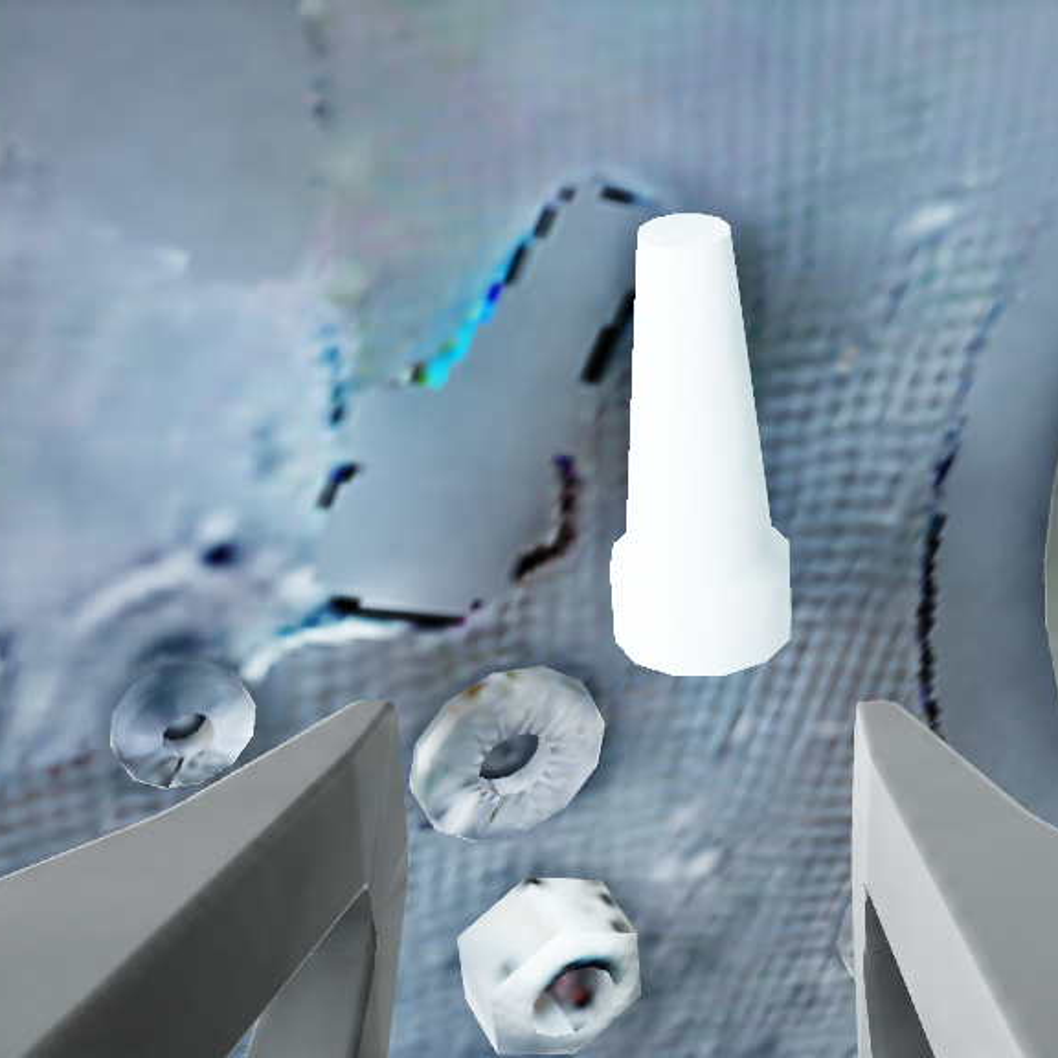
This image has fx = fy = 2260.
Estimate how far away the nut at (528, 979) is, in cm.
22.7
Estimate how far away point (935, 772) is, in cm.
13.3
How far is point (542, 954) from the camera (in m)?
0.215
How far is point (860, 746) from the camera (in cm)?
14.9
